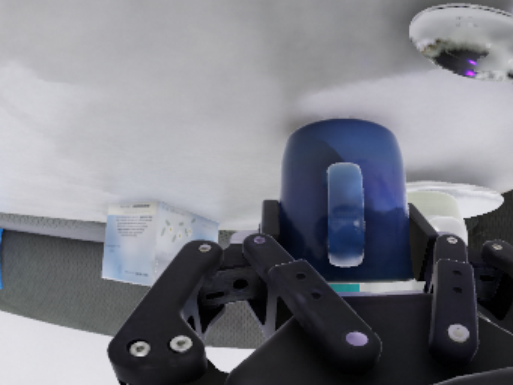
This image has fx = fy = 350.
[request] Looking down the gripper's axis, how far ahead of the tips is the white plate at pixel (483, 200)? Reply in plain English.
[reply] Close to 6.6 cm.
[request] In the photo, does the white plate appear to the left of the hand?
[reply] Nope.
